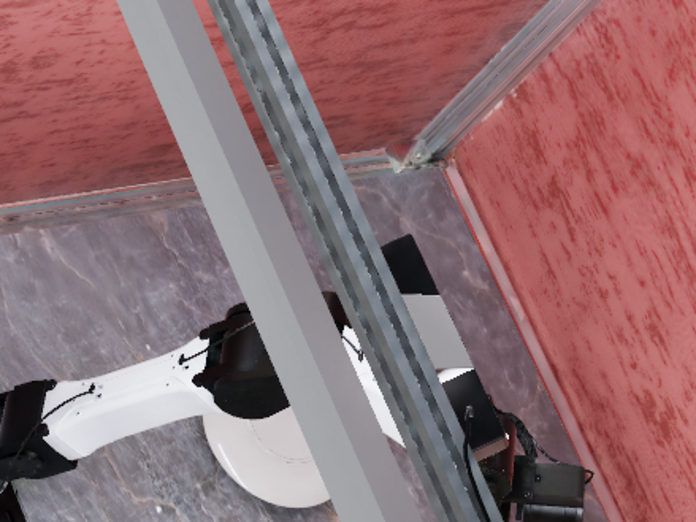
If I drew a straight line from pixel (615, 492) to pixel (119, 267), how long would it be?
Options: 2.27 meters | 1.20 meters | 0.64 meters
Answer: 0.64 meters
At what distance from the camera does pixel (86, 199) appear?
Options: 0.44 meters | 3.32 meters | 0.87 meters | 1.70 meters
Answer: 3.32 meters
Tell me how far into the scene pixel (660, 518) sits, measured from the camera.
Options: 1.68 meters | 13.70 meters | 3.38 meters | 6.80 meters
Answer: 3.38 meters
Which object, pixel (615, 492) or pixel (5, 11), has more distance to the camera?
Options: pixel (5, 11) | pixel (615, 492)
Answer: pixel (615, 492)
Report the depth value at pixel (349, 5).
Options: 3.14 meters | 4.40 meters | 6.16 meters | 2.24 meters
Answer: 3.14 meters
